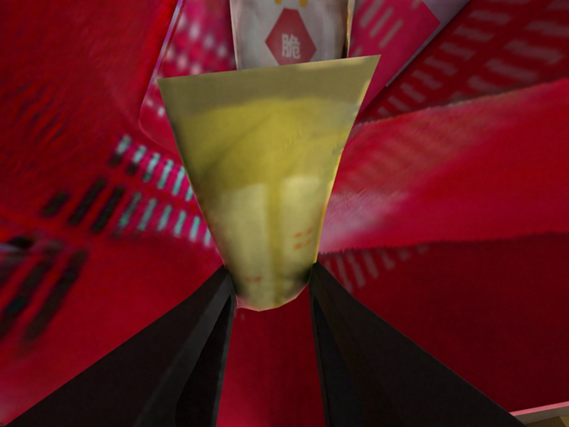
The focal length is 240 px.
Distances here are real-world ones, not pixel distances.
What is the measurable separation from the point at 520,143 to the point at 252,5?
0.170 meters

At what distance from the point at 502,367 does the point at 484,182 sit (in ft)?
0.284

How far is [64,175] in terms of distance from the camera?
6.40 inches

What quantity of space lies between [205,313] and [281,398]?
0.157 metres

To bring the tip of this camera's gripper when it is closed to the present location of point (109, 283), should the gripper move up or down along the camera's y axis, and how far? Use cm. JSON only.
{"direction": "down", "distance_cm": 2.0}

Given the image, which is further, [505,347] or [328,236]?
[328,236]

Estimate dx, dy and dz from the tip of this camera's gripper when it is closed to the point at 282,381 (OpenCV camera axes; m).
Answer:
(0.003, 0.101, 0.074)

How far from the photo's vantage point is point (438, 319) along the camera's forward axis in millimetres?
125

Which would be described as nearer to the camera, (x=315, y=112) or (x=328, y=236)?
(x=315, y=112)

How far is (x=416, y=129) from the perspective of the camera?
17.8cm

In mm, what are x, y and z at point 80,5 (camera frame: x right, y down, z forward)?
(-91, -93, 105)

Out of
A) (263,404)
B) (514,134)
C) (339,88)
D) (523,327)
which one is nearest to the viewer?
(339,88)

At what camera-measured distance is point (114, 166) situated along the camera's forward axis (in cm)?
19.6

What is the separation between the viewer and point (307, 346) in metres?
0.185

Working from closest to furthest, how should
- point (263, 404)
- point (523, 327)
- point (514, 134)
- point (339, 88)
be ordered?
point (339, 88) → point (523, 327) → point (514, 134) → point (263, 404)

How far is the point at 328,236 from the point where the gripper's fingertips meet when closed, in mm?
111

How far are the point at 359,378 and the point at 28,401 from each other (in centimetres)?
15.6

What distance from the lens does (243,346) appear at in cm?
18.3

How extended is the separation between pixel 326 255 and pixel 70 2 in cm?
20.5

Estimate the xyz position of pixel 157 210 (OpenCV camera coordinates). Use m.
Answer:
(-0.107, -0.003, 0.200)

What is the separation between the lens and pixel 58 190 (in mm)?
158

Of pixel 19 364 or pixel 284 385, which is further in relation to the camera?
pixel 284 385

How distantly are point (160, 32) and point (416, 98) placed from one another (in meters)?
0.196

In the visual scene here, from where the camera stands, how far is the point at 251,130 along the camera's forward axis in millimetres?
49

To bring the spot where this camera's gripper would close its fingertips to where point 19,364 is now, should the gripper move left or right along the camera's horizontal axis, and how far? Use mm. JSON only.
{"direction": "left", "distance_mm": 122}

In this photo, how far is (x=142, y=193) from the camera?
7.85 inches

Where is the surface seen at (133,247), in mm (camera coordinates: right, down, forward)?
(-110, 25, 172)
